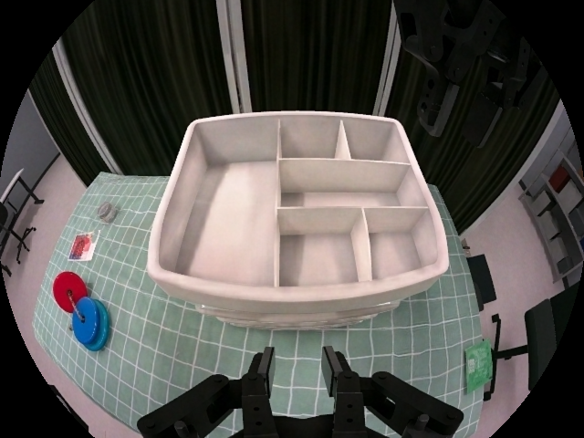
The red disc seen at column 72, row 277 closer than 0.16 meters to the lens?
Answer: No
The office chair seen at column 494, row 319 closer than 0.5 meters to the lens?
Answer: No
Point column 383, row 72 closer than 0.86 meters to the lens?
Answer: Yes
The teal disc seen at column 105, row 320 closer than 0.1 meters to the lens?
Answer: No
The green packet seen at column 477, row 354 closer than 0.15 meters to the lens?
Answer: No
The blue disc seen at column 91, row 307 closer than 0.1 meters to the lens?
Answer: No
